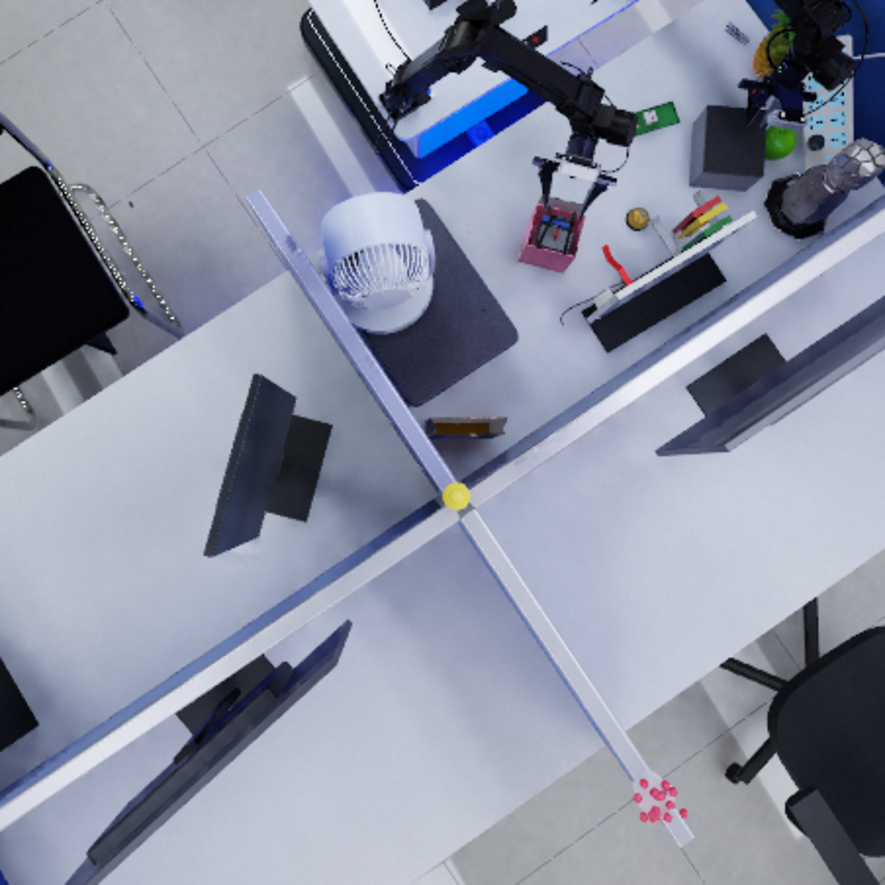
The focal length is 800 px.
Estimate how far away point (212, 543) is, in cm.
113.0
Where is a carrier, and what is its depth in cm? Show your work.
Position in the image: (533, 253)
Edges: (544, 267), (558, 209)
Apparent span = √((558 - 544)² + (267 - 209)²) = 60 px
Physical span ≈ 13.3 cm
Distance from the camera = focal length × physical span / apparent span = 800 × 13.3 / 60 = 177.3 cm
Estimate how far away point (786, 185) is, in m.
1.788
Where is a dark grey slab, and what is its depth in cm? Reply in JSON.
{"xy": [463, 333], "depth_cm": 168.3}
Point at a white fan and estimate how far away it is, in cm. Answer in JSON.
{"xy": [388, 267], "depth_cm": 150.3}
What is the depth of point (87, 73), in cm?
259.0
